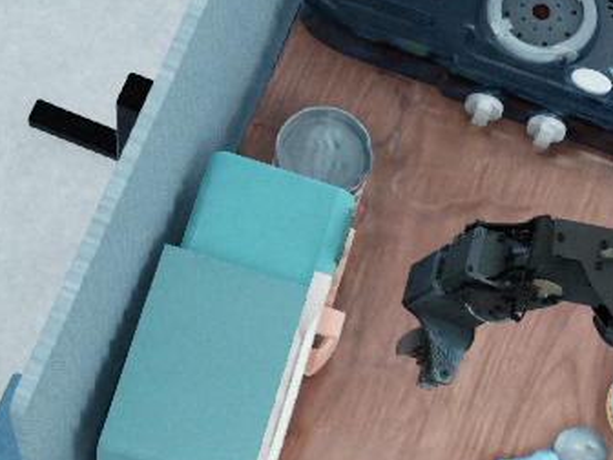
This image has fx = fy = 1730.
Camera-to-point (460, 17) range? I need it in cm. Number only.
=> 126
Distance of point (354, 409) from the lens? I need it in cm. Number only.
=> 119
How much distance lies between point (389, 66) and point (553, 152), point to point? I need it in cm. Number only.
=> 14
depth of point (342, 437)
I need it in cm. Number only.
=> 119
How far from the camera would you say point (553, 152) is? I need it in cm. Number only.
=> 128
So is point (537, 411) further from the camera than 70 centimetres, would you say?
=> Yes
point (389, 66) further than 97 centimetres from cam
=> Yes
